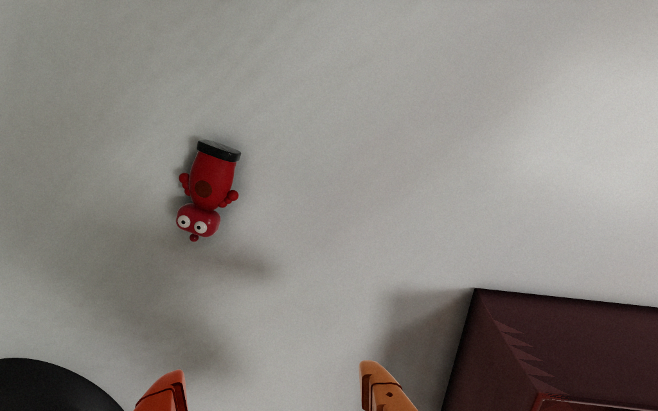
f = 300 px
**Is the red minifigure at (x=213, y=182) to the gripper's left or to its right? Use a full sentence.**
In this image, the red minifigure at (x=213, y=182) sits on the gripper's left.

**Calculate the gripper-frame translation, excluding approach, that aligns the gripper with point (x=648, y=113). Use a full sentence.**
Lining the jaws up with point (x=648, y=113) requires a translation of 125 millimetres right and 78 millimetres up.

**Can you tell me the distance from the gripper's fingers to point (x=63, y=376)? Tell me briefly.**
Measured from the fingertips, point (x=63, y=376) is 180 millimetres away.

**How far to go forward till I'm level with the red minifigure at (x=213, y=182)? Use a full sentence.**
In the gripper's forward direction, the gap from the tips to the red minifigure at (x=213, y=182) measures 40 millimetres.

**In this image, is point (x=432, y=169) less than 50 millimetres from the tips of the fingers? Answer yes or no.**
no

**Determine the axial distance between the fingertips and point (x=648, y=113). Use a full sentence.**
Only counting the approach direction, point (x=648, y=113) is forward of the fingertip plane by 39 millimetres.

